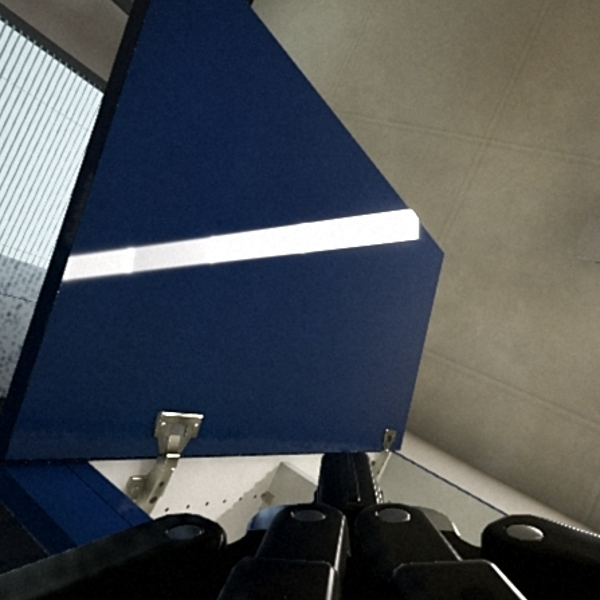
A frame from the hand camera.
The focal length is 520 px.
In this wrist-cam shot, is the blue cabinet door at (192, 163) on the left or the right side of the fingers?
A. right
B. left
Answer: B
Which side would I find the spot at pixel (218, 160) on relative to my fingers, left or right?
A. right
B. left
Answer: B
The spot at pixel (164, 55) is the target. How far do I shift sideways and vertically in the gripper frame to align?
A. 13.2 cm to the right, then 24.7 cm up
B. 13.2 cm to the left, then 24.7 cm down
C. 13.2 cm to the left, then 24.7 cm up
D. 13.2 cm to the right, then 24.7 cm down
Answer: C
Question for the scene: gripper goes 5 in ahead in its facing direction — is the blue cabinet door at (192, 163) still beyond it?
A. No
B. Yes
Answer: B
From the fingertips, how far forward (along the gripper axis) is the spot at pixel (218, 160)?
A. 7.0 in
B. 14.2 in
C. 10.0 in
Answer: B
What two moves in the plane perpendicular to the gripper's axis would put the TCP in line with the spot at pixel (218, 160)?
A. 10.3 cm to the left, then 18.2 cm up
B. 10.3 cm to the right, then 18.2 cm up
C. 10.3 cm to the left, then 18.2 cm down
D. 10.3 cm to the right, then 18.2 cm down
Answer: A
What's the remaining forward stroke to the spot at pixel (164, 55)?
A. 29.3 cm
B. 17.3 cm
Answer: A
